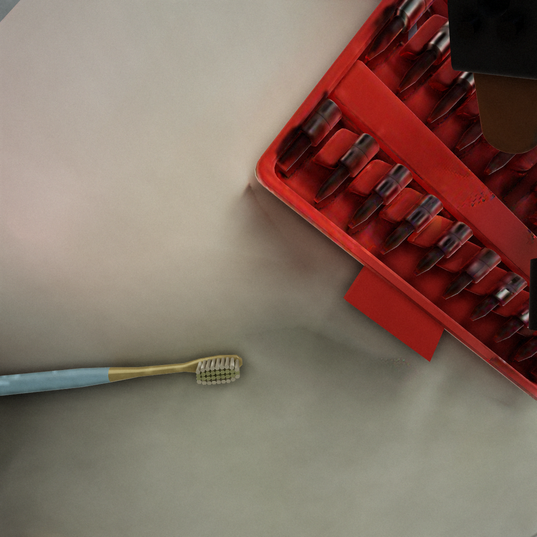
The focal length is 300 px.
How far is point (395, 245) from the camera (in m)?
0.160
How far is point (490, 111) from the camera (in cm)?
8.3
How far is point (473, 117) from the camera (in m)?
0.154
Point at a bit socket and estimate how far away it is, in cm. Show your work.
Position in the image: (327, 110)
Opposite edges: (300, 129), (318, 143)
Size in pixels = √((318 − 300)² + (143 − 129)²) = 23 px
True size ≈ 1.1 cm
Depth = focal length × true size ÷ size in pixels = 300 × 1.1 ÷ 23 = 14.3 cm
